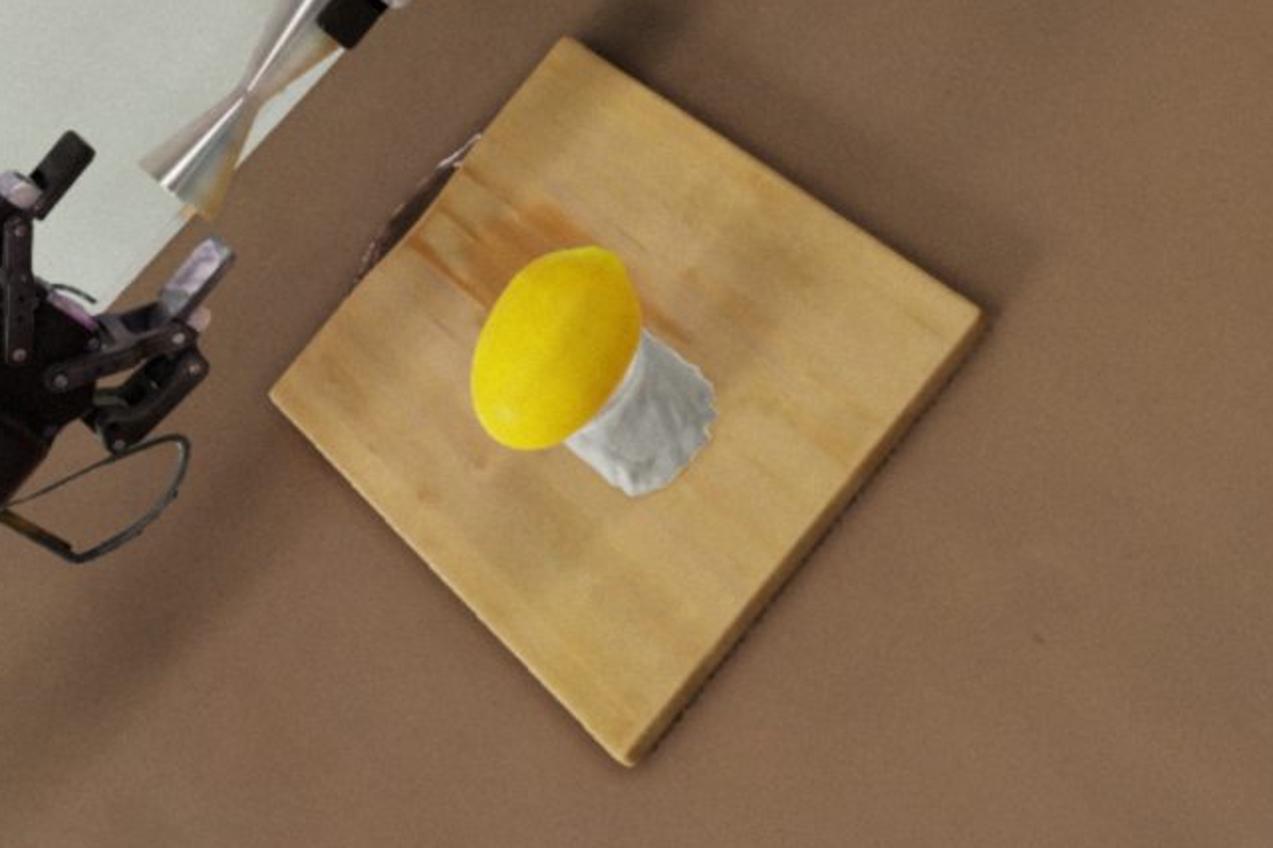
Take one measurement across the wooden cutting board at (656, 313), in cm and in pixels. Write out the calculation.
Physical size ≈ 24.1 cm
Opposite edges: (443, 579), (772, 170)
Size in pixels = sqrt((772 - 443)^2 + (579 - 170)^2) = 525 px
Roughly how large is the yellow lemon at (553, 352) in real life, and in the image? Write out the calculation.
Physical size ≈ 9.1 cm
Opposite edges: (508, 444), (605, 250)
Size in pixels = sqrt((605 - 508)^2 + (444 - 250)^2) = 217 px
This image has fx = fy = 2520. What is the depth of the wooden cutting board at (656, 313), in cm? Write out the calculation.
Depth = focal length * physical size / size in pixels = 2520 * 24.1 / 525 = 115.7 cm
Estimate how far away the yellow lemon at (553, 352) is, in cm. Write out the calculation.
Depth = focal length * physical size / size in pixels = 2520 * 9.1 / 217 = 105.7 cm
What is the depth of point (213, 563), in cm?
126.9
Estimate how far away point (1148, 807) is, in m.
0.908
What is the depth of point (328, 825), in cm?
113.2
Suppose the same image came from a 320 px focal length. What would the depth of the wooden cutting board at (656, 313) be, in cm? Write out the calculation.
Depth = focal length * physical size / size in pixels = 320 * 24.1 / 525 = 14.7 cm
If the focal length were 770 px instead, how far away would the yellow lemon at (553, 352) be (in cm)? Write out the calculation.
Depth = focal length * physical size / size in pixels = 770 * 9.1 / 217 = 32.3 cm
